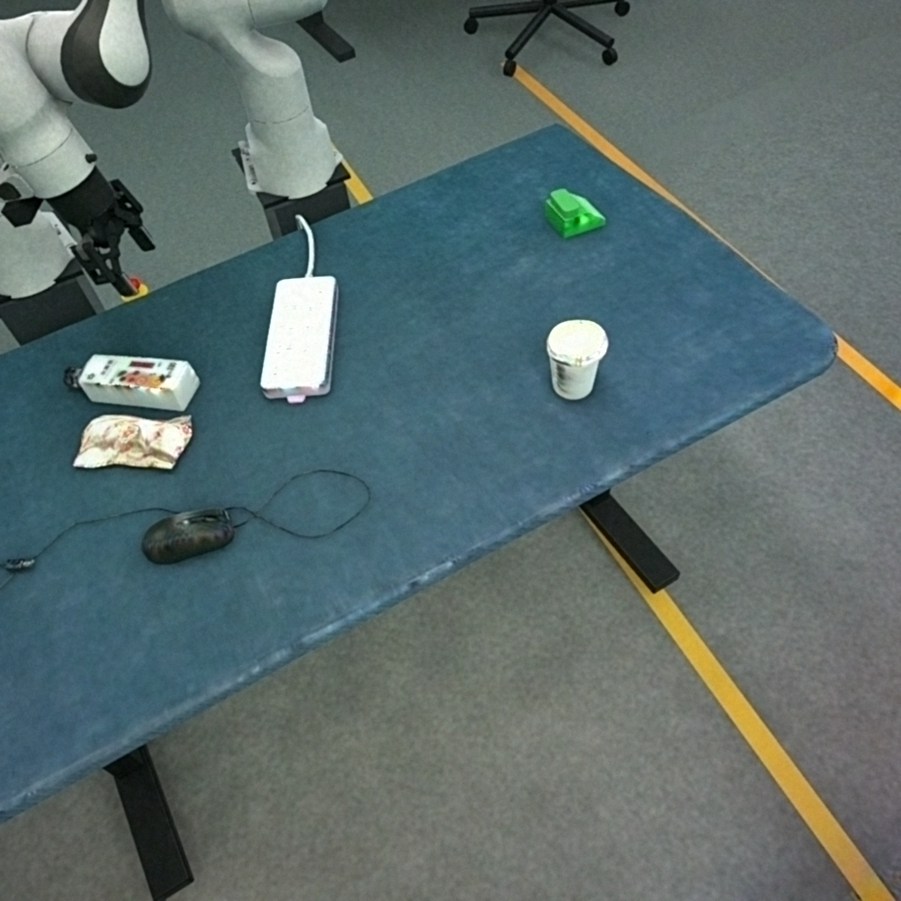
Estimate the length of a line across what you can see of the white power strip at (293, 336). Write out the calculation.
Actual size ≈ 10.3 cm
Edges: (269, 333), (333, 343)
Size in pixels = √((333 − 269)² + (343 − 333)²) = 65 px
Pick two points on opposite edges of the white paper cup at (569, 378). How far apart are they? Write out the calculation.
Actual size ≈ 5.7 cm
Edges: (552, 377), (593, 380)
Size in pixels = √((593 − 552)² + (380 − 377)²) = 41 px
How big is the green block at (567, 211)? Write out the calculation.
Actual size ≈ 8.4 cm
Edges: (550, 194), (586, 230)
Size in pixels = √((586 − 550)² + (230 − 194)²) = 51 px
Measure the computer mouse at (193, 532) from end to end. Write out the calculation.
Actual size ≈ 11.8 cm
Edges: (140, 549), (231, 520)
Size in pixels = √((231 − 140)² + (549 − 520)²) = 96 px
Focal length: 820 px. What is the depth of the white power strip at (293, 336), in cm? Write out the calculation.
Depth = focal length × actual size ÷ size in pixels = 820 × 10.3 ÷ 65 = 129.9 cm
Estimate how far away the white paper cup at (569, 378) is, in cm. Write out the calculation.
Depth = focal length × actual size ÷ size in pixels = 820 × 5.7 ÷ 41 = 114.0 cm
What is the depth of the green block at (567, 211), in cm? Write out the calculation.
Depth = focal length × actual size ÷ size in pixels = 820 × 8.4 ÷ 51 = 135.1 cm
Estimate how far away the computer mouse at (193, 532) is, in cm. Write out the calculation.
Depth = focal length × actual size ÷ size in pixels = 820 × 11.8 ÷ 96 = 100.8 cm
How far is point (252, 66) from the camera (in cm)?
129.6
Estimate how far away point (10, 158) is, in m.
0.939
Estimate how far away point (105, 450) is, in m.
1.137
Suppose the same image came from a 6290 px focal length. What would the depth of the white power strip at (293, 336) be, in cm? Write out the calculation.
Depth = focal length × actual size ÷ size in pixels = 6290 × 10.3 ÷ 65 = 996.7 cm
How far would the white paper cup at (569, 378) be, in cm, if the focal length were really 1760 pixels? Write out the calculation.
Depth = focal length × actual size ÷ size in pixels = 1760 × 5.7 ÷ 41 = 244.7 cm
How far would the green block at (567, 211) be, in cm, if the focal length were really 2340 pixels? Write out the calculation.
Depth = focal length × actual size ÷ size in pixels = 2340 × 8.4 ÷ 51 = 385.4 cm
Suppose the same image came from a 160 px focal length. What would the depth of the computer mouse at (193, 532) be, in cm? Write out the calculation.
Depth = focal length × actual size ÷ size in pixels = 160 × 11.8 ÷ 96 = 19.7 cm
